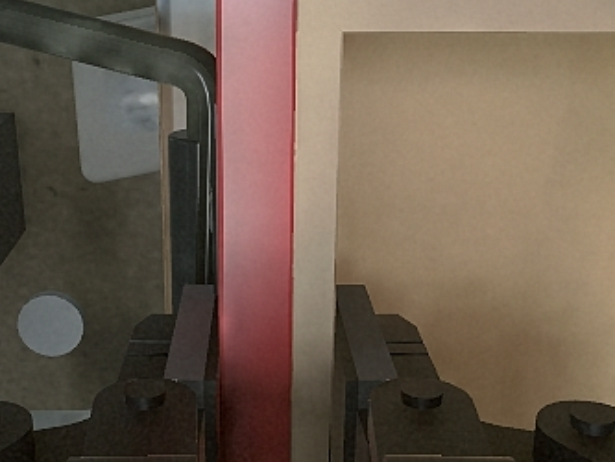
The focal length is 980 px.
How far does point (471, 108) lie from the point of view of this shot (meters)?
0.206 m, roughly.
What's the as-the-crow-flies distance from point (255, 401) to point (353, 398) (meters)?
Straight line: 0.014 m.
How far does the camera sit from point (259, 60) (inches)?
Approximately 4.5 in.
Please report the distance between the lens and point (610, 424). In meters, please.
I'd estimate 0.107 m.
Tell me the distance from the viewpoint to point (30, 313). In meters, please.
It's about 0.817 m away.
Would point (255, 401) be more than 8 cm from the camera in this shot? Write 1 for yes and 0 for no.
1
